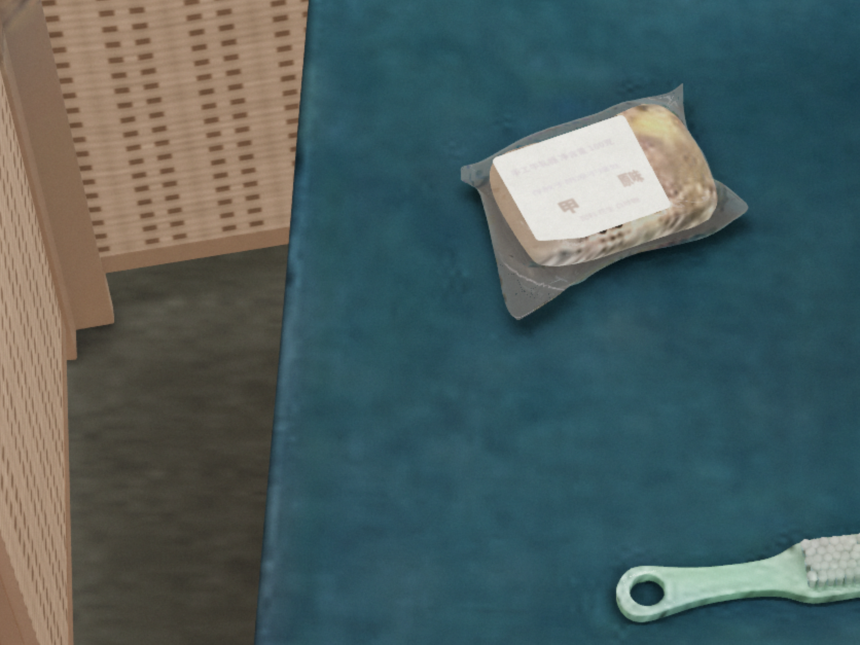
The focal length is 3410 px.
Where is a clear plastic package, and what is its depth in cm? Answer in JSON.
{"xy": [605, 187], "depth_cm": 189.2}
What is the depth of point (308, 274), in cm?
191.8
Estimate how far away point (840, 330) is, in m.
1.870
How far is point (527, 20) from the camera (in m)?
2.007
